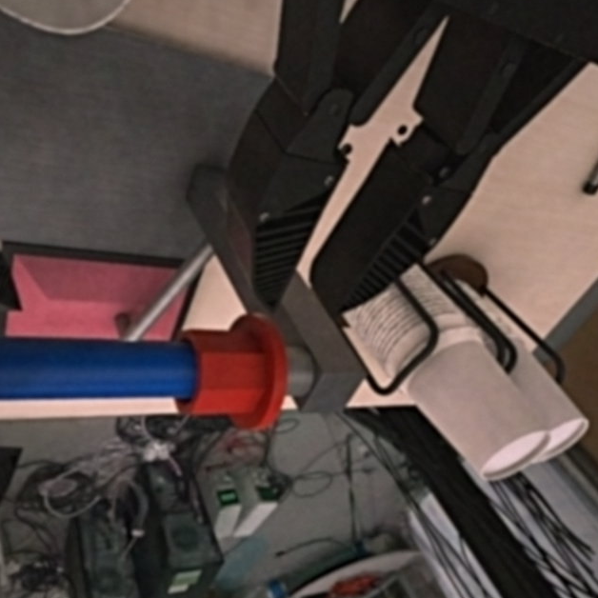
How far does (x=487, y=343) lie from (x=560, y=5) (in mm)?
380

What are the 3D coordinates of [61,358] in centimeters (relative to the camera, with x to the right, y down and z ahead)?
(-8.3, 2.1, 18.2)

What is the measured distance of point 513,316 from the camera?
547mm

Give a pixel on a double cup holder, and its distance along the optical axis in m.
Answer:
(470, 272), 0.558 m

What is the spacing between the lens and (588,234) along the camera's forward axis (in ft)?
2.03

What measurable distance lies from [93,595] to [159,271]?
1362mm

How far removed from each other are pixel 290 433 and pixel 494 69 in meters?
1.73

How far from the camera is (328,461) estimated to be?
2.04m

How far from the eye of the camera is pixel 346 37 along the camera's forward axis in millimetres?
165

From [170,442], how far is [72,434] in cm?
30.3

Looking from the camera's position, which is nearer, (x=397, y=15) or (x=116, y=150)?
(x=397, y=15)

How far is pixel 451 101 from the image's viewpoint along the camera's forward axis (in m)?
0.18

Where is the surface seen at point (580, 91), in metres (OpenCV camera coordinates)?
(0.216, -0.159, 0.483)

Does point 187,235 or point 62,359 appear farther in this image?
point 187,235

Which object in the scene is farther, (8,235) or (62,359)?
(8,235)

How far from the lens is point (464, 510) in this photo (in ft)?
4.53

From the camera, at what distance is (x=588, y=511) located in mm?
1738

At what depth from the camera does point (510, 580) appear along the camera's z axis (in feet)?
4.15
